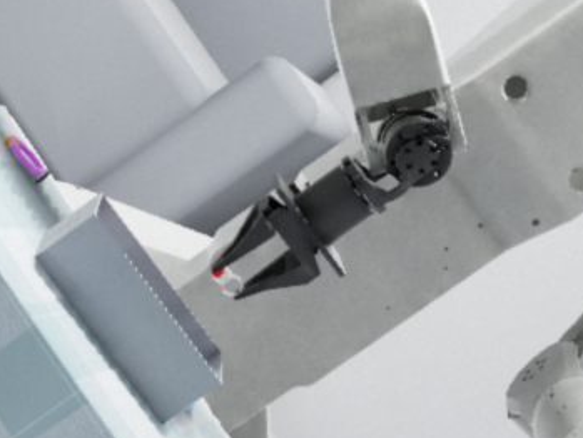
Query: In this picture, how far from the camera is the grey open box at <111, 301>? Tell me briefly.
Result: 5.6 ft.
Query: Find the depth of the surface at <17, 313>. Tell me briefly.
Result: Maybe 5.2 ft.
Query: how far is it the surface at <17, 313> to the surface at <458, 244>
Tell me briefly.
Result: Just about 2.4 ft.
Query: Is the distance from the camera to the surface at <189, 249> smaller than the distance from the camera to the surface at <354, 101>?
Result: no
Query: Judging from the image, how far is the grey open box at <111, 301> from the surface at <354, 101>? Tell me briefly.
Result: Looks like 1.0 ft.
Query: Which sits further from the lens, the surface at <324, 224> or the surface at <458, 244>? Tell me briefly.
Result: Looks like the surface at <458, 244>.
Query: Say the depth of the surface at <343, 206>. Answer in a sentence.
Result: I'd estimate 6.0 ft.
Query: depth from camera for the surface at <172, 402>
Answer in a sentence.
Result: It's about 5.7 ft away.
